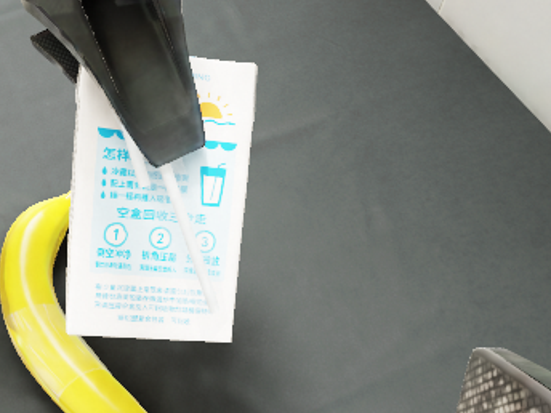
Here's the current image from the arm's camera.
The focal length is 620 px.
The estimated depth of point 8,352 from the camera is 0.357 m.
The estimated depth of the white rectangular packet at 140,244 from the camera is 0.225 m.
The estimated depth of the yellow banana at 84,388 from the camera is 0.317 m.
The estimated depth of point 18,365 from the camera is 0.354 m.
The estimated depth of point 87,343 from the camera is 0.367 m.
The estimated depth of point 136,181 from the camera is 0.224 m.
